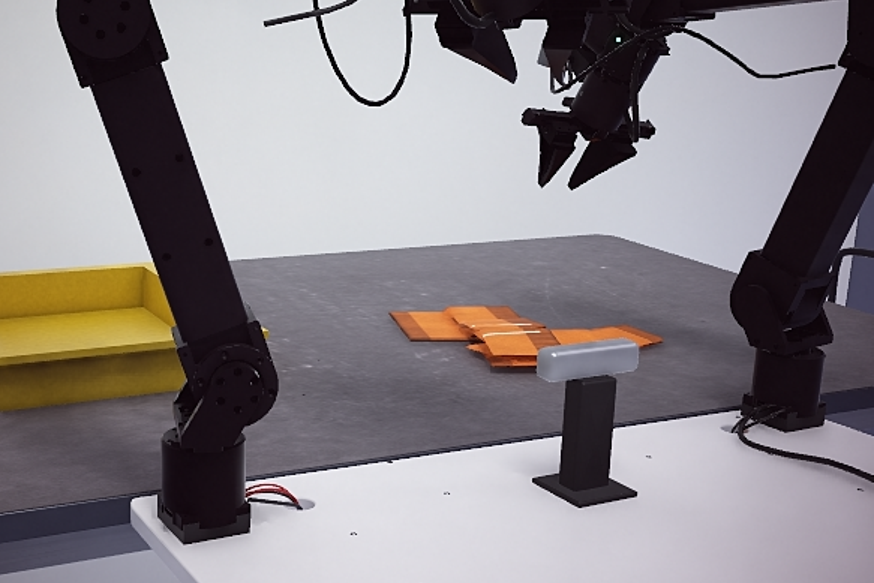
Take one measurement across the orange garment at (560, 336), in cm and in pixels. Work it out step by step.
Physical span ~ 30.3 cm
Edges: (406, 336), (659, 336)
Span in pixels = 659 - 406 = 253 px
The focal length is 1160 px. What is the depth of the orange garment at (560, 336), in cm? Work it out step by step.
Distance = focal length * physical span / span in pixels = 1160 * 30.3 / 253 = 138.9 cm
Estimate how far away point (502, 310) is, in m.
1.46
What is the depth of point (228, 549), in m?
0.81
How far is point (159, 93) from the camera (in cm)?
75.2
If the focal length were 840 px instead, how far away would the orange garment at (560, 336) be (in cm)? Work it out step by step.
Distance = focal length * physical span / span in pixels = 840 * 30.3 / 253 = 100.6 cm
